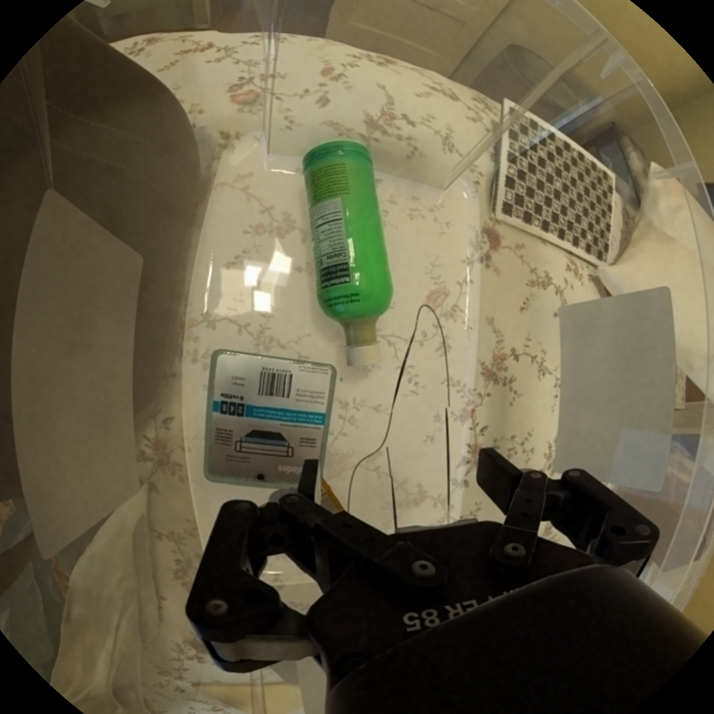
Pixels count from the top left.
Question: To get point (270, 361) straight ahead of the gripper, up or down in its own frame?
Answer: Up.

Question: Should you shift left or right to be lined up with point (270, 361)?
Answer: Left.

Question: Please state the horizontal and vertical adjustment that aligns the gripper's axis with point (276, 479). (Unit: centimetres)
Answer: Left by 8.6 cm and down by 5.1 cm.

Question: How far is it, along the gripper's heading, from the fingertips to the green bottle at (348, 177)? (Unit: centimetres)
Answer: 8.4 cm.

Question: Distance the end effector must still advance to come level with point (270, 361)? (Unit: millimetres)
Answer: 81 mm.

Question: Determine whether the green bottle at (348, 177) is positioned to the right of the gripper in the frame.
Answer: Nope.

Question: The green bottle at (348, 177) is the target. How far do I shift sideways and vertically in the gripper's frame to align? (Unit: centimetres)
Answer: Left by 2.5 cm and up by 20.0 cm.

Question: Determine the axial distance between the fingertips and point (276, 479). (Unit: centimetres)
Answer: 7.5 cm.

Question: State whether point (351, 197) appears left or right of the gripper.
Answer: Left.

